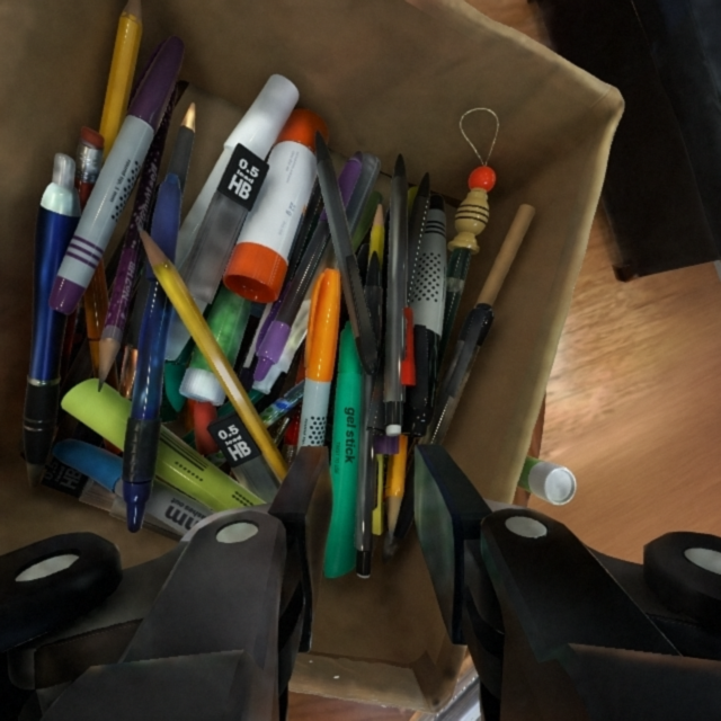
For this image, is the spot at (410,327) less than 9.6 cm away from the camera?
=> No.
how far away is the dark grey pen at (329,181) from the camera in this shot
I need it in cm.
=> About 17.0 cm from the camera.
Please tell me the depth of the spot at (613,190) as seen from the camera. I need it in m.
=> About 1.296 m from the camera.
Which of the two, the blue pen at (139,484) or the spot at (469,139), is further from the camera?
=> The spot at (469,139) lies farther out.
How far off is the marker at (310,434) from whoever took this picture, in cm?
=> Depth: 16.3 cm.
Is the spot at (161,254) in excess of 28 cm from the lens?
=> No.
